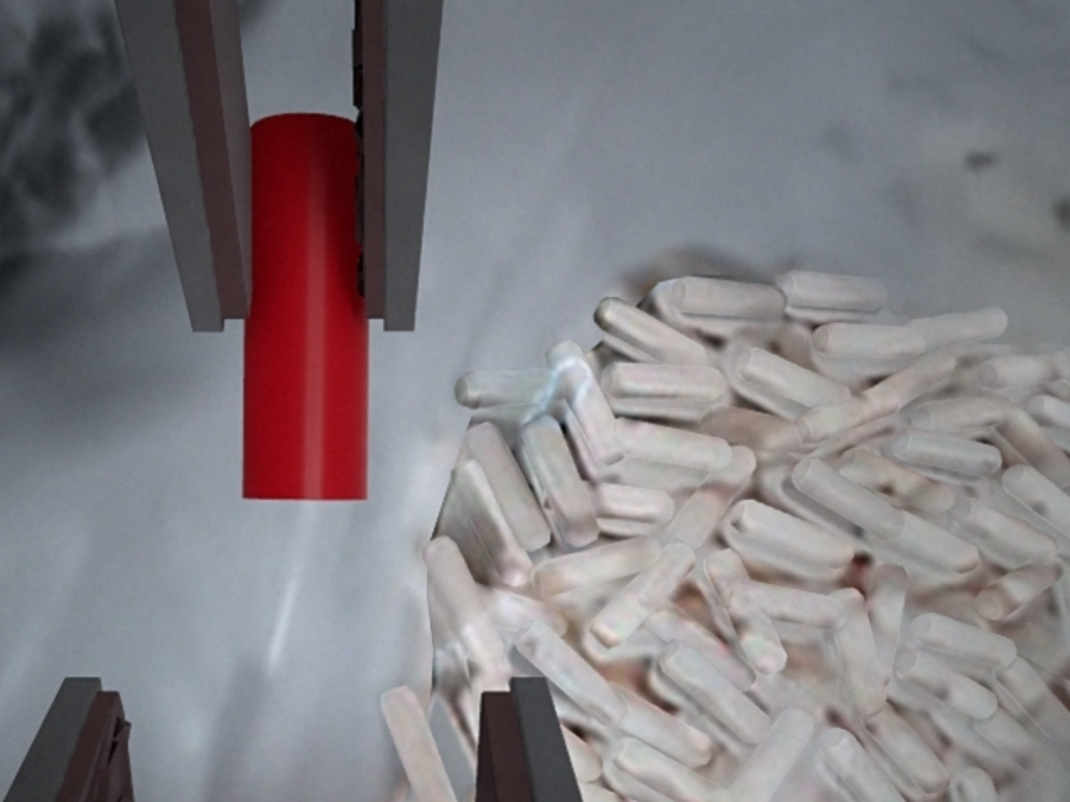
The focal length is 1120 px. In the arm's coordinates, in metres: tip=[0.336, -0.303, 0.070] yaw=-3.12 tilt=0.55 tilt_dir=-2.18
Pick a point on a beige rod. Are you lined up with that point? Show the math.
Beige rod: pixel (562, 488)
Where the gripper would land: (128, 608)
Error right in the picture ≈ 0.101 m
Error up in the picture ≈ 0.027 m
Picture right, in the arm's axes = (cos(yaw), sin(yaw)) = (cos(-3.12), sin(-3.12)) = (-1.000, -0.022)
Picture up, in the arm's axes = (-sin(yaw), cos(yaw)) = (0.022, -1.000)
Move = error right × picture right + error up × picture up = 0.101 × (-1.000, -0.022) + 0.027 × (0.022, -1.000) = (-0.100, -0.029) m
Goal = tip + move = (0.336, -0.303) + (-0.100, -0.029) = (0.236, -0.332) m
Length of the move = √((-0.100)² + (-0.029)²) = 0.104 m
Lined up (within 0.02 m)? 0.104 ≥ 0.02, so no
